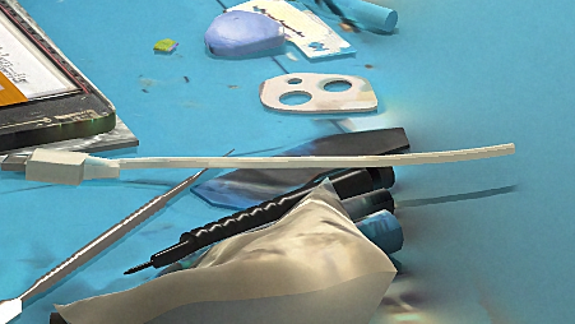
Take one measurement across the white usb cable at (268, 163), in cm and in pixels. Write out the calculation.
Physical size ≈ 14.9 cm
Edges: (1, 167), (442, 162)
Size in pixels = √((442 - 1)² + (167 - 162)²) = 441 px
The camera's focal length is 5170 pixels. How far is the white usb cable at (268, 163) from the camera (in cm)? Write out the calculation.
Depth = focal length · physical size / size in pixels = 5170 · 14.9 / 441 = 174.7 cm
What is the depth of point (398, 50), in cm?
184.7
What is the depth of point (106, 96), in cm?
180.7
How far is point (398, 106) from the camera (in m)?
1.802
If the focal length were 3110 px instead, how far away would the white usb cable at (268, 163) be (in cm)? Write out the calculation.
Depth = focal length · physical size / size in pixels = 3110 · 14.9 / 441 = 105.1 cm
